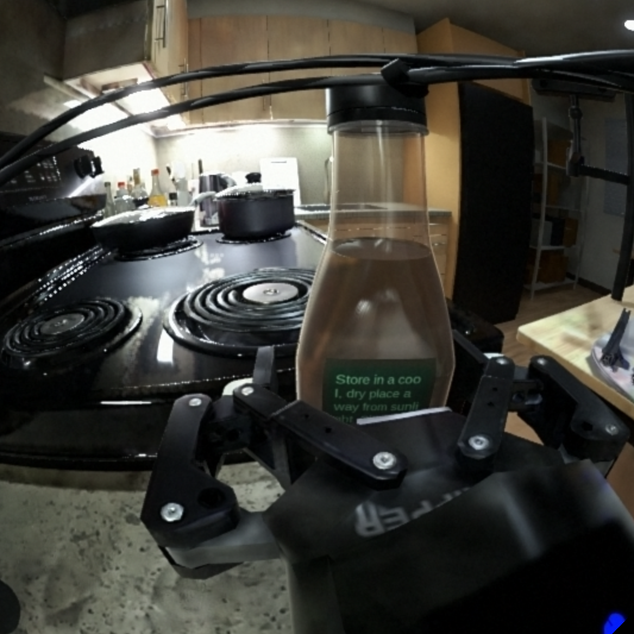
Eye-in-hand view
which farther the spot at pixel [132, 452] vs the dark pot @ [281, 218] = the dark pot @ [281, 218]
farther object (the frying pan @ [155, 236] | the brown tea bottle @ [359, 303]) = the frying pan
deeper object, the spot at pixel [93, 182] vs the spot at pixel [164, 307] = the spot at pixel [93, 182]
